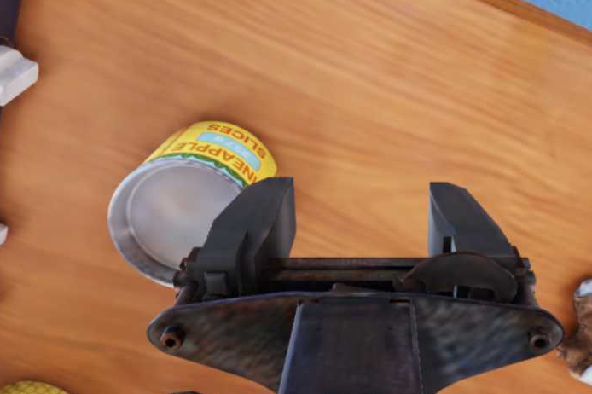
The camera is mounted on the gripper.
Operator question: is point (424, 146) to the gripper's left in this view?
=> No
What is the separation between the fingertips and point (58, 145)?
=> 18.9 centimetres
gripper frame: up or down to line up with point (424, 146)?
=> Down
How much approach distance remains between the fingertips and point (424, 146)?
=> 9.7 centimetres
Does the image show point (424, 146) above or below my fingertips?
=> Above
